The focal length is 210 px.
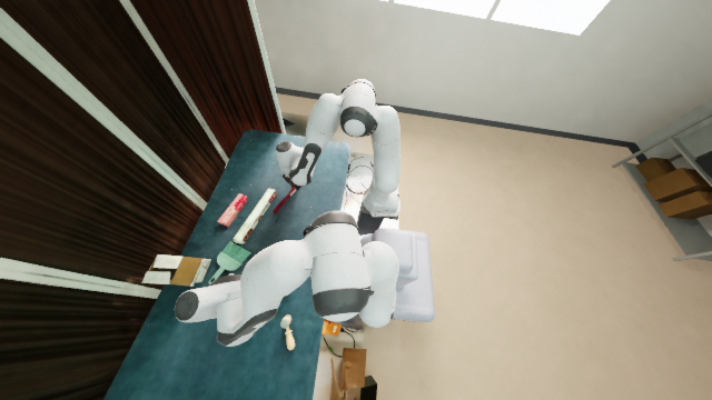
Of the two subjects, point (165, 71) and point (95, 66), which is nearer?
point (95, 66)

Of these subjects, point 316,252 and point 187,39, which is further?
point 187,39

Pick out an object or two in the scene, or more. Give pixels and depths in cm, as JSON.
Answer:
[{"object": "open cardboard box", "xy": [164, 275], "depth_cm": 80.9}, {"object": "small green brush", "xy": [229, 252], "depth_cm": 102.1}, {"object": "long pink box", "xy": [227, 219], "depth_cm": 107.7}]

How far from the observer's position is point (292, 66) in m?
2.46

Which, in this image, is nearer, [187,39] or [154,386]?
[154,386]

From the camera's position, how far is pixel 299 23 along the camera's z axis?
209.8cm

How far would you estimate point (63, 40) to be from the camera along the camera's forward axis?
0.76 metres

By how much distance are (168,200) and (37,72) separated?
28.16 inches

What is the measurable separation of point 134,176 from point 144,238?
1.067 ft

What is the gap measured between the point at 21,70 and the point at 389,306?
4.475ft

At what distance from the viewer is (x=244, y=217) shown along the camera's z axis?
1.13 m

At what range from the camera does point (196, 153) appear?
152.4 centimetres

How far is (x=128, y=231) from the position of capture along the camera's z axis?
1022 millimetres

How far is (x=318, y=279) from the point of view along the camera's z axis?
38.6 cm

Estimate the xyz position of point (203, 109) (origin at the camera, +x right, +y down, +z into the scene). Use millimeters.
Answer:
(-1085, -643, 1499)

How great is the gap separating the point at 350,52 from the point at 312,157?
2040 mm

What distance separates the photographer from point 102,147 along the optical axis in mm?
906

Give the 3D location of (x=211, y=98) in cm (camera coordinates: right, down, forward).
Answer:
(-94.8, -67.0, 139.0)
